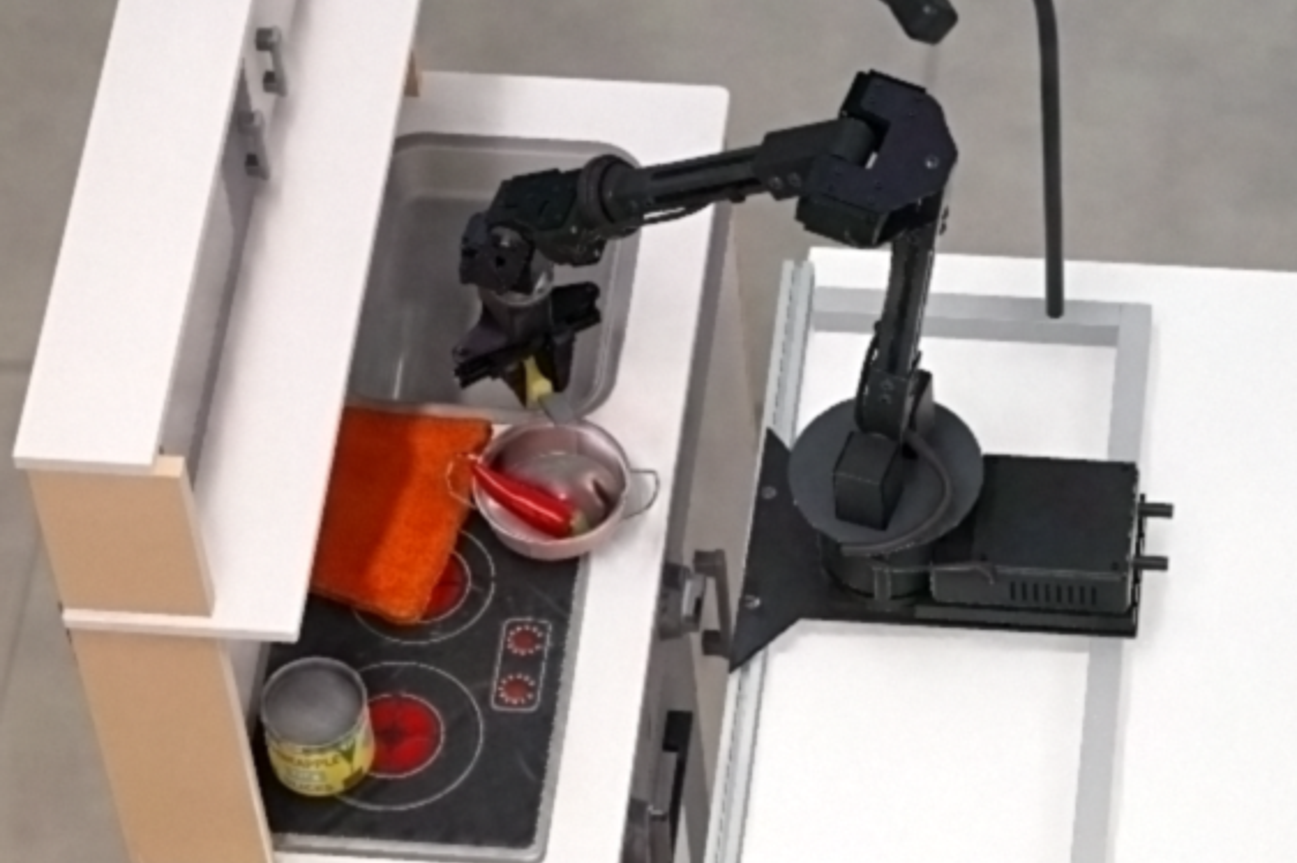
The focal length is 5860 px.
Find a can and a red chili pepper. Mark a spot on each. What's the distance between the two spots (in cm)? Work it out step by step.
Can: at (345, 774), depth ~ 349.2 cm
Red chili pepper: at (522, 508), depth ~ 359.0 cm
Difference across the image ~ 18.6 cm
Depth difference = 359.0 - 349.2 = 9.8 cm
Distance = sqrt(difference across the image**2 + depth difference**2) = sqrt(18.6**2 + 9.8**2) = 21.0 cm
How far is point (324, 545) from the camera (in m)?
3.601
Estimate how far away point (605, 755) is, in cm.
352.2
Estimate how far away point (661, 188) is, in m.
3.365
